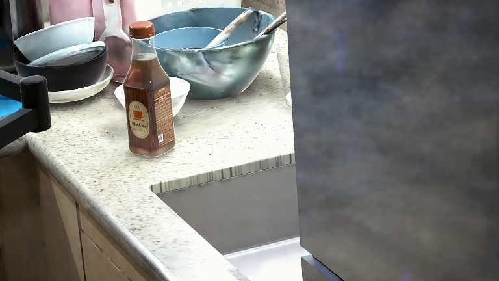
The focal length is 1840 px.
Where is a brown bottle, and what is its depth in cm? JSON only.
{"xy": [147, 125], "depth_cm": 296.3}
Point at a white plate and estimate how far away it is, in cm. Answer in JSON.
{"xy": [107, 73], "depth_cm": 333.0}
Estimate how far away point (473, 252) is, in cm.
148.2
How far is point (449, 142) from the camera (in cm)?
148.1
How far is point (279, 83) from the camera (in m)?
3.289
